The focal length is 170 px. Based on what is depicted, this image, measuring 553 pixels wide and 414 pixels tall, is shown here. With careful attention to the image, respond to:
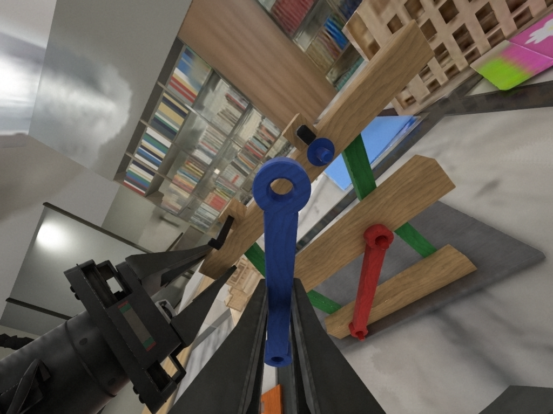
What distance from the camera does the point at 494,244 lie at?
17.7 cm

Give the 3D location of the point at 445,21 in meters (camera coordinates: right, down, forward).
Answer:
(0.333, -0.366, 0.325)

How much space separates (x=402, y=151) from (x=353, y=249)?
13.93 inches

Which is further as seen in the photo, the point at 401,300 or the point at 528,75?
the point at 528,75

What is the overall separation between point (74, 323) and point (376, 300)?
0.277 meters

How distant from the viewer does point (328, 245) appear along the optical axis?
161 millimetres

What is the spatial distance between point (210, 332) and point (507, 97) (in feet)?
3.235

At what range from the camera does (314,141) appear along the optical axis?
0.381ft

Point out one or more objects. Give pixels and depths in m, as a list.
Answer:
- red brace (368, 268): 0.161 m
- blue brace (279, 222): 0.067 m
- pink booklet (505, 76): 0.276 m

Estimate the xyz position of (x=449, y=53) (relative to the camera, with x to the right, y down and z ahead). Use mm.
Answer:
(365, -324, 348)

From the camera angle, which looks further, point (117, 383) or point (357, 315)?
point (357, 315)

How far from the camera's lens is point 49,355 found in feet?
0.283

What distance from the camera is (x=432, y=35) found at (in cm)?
34.2

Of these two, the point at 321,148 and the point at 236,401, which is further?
the point at 321,148

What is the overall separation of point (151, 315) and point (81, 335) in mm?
33

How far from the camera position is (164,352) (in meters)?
0.102

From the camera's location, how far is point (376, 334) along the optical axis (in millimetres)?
215

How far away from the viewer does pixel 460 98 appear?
33.8 centimetres
